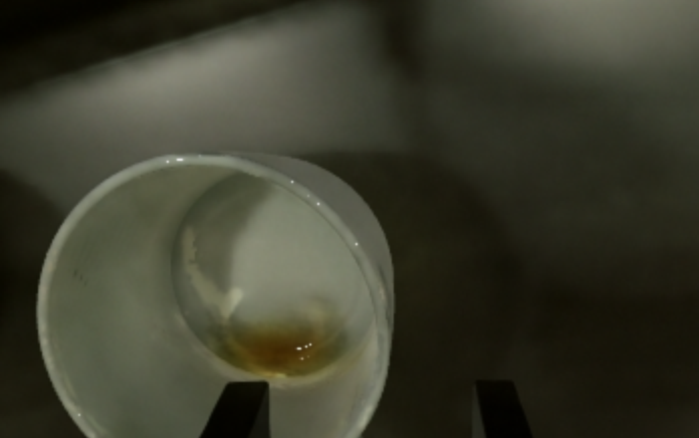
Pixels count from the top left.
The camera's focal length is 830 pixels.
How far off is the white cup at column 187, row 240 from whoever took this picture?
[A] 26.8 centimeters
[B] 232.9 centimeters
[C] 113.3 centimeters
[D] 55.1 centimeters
A
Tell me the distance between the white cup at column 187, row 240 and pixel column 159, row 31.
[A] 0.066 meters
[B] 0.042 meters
A
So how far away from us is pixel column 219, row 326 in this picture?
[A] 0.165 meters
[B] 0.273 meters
B
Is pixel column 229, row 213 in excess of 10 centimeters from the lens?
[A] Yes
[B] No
A
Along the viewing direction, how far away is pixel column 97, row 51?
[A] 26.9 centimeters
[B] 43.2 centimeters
A
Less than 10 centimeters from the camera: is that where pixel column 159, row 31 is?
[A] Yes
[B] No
B
